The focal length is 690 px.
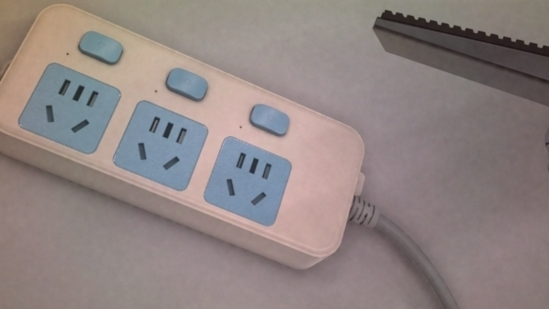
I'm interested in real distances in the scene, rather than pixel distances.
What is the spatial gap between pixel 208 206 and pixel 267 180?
0.03 m

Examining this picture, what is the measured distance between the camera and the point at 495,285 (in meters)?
0.36

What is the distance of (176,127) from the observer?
0.998 ft

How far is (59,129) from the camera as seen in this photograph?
0.29 m

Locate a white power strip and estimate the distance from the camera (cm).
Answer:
(80, 82), 29.8 cm

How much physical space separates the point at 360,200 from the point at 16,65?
0.17 metres

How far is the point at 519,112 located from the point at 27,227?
0.921ft

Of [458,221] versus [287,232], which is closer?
[287,232]

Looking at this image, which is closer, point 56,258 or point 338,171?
point 56,258

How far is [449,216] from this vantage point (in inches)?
14.39

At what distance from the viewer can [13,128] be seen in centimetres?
28.2

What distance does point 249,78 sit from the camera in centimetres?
35.9

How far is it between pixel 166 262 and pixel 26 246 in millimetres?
61

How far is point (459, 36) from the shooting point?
0.740 ft

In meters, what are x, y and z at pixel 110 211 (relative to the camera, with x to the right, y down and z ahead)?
(-0.075, 0.026, 0.311)

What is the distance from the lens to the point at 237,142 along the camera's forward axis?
12.22 inches

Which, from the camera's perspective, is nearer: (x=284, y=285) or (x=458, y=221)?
(x=284, y=285)

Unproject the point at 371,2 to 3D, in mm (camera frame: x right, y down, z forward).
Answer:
(57, -89, 403)
